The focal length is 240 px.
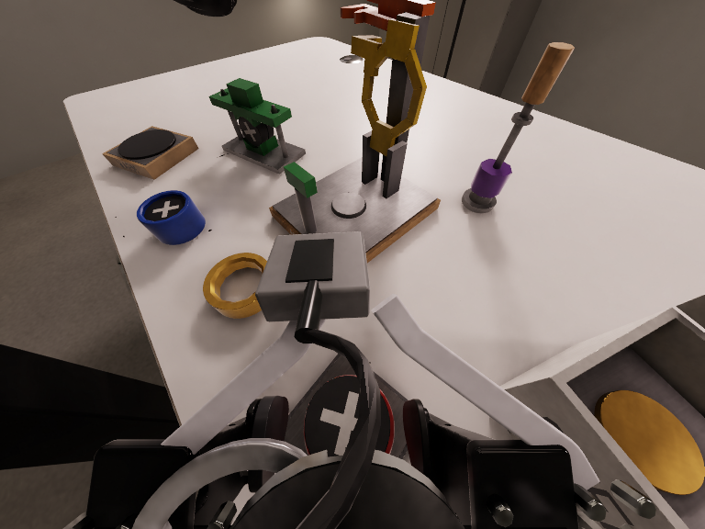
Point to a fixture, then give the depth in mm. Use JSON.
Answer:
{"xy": [348, 196], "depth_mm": 328}

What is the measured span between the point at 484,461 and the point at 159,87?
90.1 centimetres

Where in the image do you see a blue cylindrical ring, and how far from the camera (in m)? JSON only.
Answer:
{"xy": [184, 218], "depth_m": 0.298}

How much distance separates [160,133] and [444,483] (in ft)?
1.956

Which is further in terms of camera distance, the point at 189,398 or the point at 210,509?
the point at 189,398

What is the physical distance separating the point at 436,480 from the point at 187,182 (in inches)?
18.69

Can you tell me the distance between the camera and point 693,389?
0.165 m

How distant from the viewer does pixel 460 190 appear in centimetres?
37.1

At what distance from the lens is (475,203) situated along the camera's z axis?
0.339 meters

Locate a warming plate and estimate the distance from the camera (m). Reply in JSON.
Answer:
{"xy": [158, 155], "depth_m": 0.393}

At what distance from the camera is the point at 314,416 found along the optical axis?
5.32 inches

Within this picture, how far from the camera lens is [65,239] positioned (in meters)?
1.307

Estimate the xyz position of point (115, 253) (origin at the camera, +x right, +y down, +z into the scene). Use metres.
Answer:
(-1.229, -0.059, 1.249)

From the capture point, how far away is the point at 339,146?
0.444 m

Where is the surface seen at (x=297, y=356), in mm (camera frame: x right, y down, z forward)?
(-17, 29, 75)

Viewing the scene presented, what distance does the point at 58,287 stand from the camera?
3.725 ft

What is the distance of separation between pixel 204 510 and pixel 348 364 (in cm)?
14.0

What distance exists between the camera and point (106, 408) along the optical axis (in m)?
0.242

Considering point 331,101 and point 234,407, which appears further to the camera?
point 331,101

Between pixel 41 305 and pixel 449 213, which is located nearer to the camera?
pixel 449 213

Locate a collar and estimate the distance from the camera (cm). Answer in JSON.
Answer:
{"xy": [241, 309], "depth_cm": 24.3}
